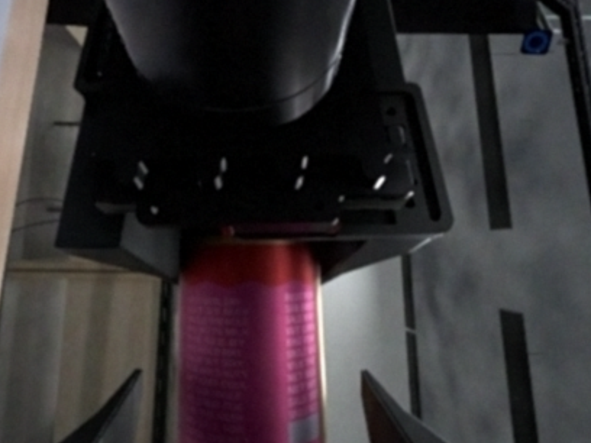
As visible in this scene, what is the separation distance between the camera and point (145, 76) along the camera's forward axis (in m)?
0.08

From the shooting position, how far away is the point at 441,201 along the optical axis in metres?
0.11

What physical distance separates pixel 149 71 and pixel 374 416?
13.8 cm

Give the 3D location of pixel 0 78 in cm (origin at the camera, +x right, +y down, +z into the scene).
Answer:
(-37.1, -17.9, 41.1)

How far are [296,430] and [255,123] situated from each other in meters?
0.11

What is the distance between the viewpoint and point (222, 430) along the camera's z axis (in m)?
0.14

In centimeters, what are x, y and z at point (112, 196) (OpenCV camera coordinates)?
(-4.6, -0.7, 9.0)

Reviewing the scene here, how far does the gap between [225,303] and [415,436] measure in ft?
0.23

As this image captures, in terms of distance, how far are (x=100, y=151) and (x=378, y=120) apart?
70mm

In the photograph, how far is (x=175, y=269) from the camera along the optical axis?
0.16 meters

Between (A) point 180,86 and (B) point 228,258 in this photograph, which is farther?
(B) point 228,258

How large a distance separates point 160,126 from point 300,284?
0.08 m

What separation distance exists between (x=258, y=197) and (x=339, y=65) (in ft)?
0.14

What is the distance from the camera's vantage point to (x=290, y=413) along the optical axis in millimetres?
143

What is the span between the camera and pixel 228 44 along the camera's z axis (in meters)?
0.06

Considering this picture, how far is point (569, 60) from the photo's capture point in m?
1.25

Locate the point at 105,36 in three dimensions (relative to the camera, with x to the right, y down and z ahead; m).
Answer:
(-0.068, -0.066, 0.120)

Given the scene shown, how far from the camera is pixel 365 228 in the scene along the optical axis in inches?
4.14

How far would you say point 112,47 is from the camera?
0.320 ft

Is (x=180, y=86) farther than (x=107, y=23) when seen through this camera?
No
